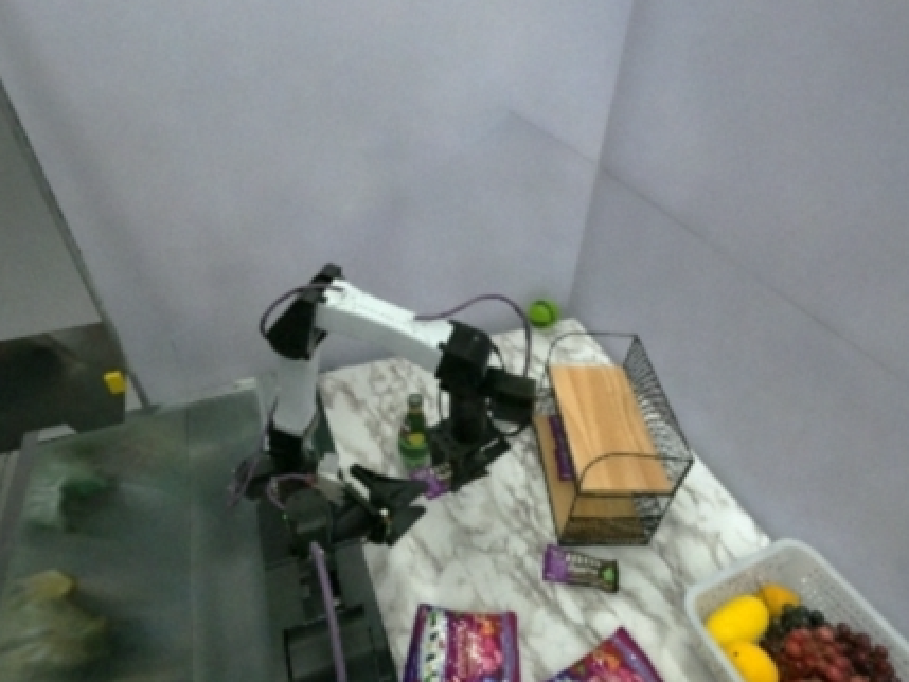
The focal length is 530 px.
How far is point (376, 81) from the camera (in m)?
0.94
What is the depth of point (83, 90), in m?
0.79
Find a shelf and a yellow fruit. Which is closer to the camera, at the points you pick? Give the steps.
Shelf: at (607, 460), depth ≈ 88.7 cm
Yellow fruit: at (757, 666), depth ≈ 72.3 cm
Compare the depths: 72.3 < 88.7
Answer: yellow fruit
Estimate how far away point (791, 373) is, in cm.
87.7
